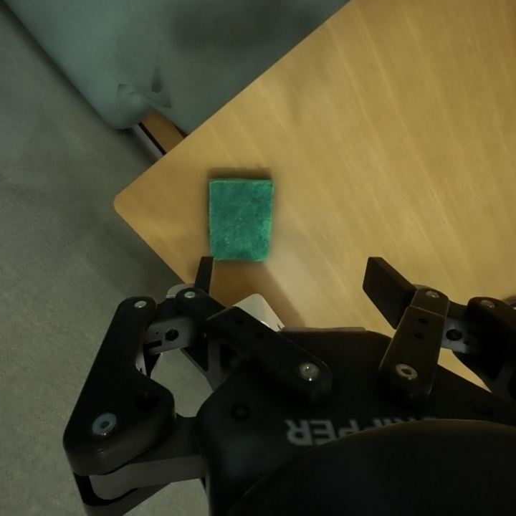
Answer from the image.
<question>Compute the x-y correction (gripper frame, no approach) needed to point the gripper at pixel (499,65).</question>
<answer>The sideways and vertical offset from the gripper's axis to pixel (499,65) is 20.1 cm right and 12.6 cm up.</answer>
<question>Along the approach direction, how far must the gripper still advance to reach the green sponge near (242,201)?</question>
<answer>Approximately 10.9 cm.</answer>
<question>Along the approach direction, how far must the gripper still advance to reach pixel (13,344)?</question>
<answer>Approximately 2.8 cm.</answer>
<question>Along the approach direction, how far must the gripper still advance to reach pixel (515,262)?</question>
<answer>Approximately 12.7 cm.</answer>
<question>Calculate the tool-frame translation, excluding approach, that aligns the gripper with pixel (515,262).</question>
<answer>Move the gripper 28.9 cm right and 6.8 cm down.</answer>
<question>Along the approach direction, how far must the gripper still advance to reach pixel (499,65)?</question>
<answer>Approximately 12.6 cm.</answer>
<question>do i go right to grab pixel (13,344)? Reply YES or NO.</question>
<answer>NO</answer>
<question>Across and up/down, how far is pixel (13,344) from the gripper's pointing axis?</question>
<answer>The in-plane displacement from the gripper axis to pixel (13,344) amounts to 20.9 cm left and 8.5 cm down.</answer>
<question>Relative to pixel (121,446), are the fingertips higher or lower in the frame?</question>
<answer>In the frame, the fingertips appear higher than pixel (121,446).</answer>
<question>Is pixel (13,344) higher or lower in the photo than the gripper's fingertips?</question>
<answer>Pixel (13,344) is lower in the photo.</answer>
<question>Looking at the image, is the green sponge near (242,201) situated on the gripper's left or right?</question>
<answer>Left, I think.</answer>
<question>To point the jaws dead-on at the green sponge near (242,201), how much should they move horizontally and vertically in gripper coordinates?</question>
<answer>Go 2.3 cm left and 1.1 cm up.</answer>
